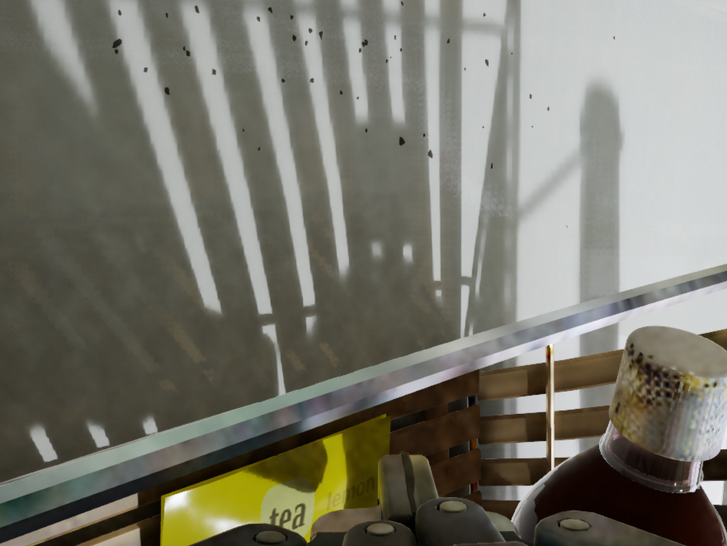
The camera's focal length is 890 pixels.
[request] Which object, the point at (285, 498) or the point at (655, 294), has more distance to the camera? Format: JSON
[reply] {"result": "point at (285, 498)"}
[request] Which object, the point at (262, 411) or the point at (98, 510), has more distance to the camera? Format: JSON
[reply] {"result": "point at (98, 510)"}
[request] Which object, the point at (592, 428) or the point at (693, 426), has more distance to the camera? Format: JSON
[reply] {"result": "point at (592, 428)"}
